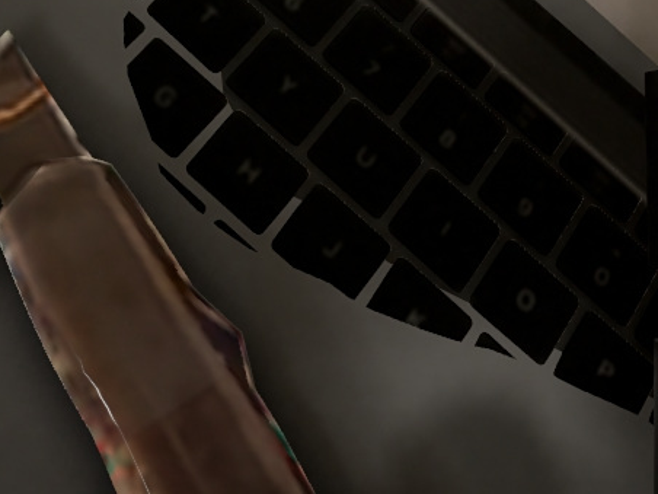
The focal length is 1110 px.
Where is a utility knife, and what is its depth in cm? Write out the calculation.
Pixel: (147, 363)
Edge pixels: (33, 325), (173, 255)
Apparent span = sqrt((173 - 33)^2 + (325 - 255)^2) = 157 px
Real span: about 2.3 cm
Depth = focal length * real span / apparent span = 1110 * 2.3 / 157 = 16.3 cm
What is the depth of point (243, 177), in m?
0.187
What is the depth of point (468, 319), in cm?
19.1
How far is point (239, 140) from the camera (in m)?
0.189
